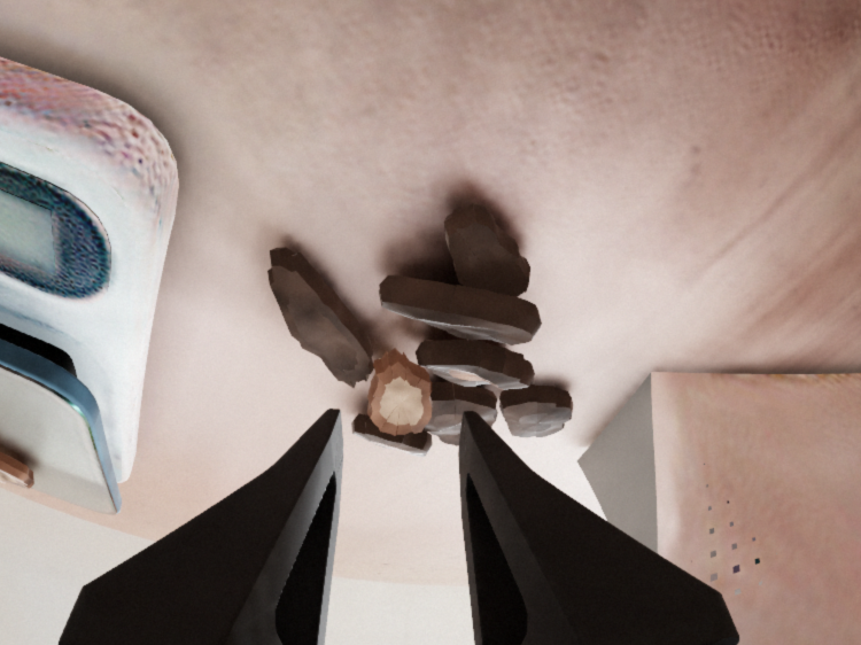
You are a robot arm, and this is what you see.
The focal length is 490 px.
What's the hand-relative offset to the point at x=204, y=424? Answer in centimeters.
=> left: 6.8 centimeters, down: 2.9 centimeters, forward: 3.1 centimeters
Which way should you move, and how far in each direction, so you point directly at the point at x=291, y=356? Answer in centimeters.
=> left: 2.8 centimeters, up: 1.1 centimeters
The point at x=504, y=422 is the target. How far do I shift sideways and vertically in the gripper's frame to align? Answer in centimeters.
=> right: 3.2 centimeters, down: 2.4 centimeters
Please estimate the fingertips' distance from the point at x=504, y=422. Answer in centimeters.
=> 4.9 centimeters
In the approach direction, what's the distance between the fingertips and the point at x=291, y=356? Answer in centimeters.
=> 1.5 centimeters
